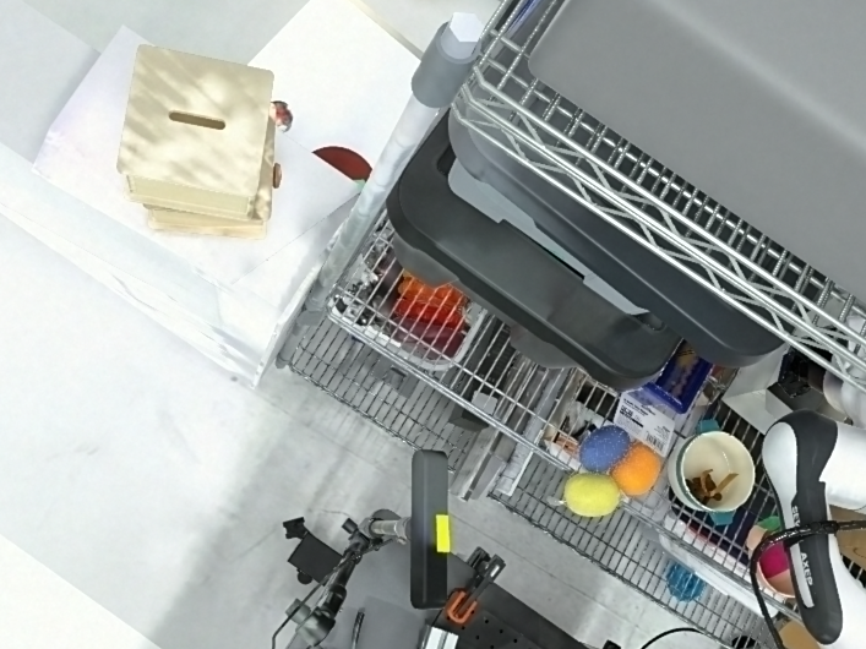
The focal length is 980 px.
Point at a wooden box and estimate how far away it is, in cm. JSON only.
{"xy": [208, 148], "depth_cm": 118.2}
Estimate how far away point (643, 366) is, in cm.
128.6
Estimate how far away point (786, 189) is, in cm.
65.0
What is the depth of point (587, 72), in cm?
65.8
